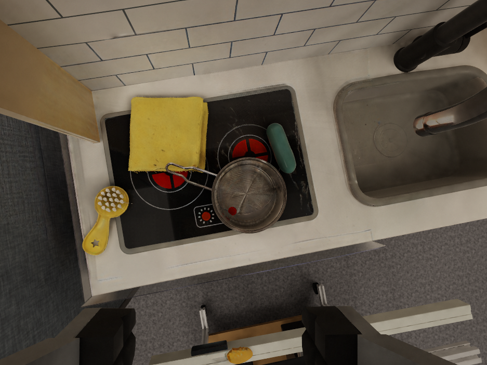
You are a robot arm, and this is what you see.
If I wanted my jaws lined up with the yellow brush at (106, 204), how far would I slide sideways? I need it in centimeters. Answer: 13.8 centimeters to the left
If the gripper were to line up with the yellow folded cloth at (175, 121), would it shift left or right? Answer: Left
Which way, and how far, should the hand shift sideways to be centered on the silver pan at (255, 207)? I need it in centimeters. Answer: 5.3 centimeters to the right
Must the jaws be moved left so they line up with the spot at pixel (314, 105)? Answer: No
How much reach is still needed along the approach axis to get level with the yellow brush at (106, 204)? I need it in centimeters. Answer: 23.7 centimeters
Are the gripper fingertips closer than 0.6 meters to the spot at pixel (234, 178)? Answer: Yes
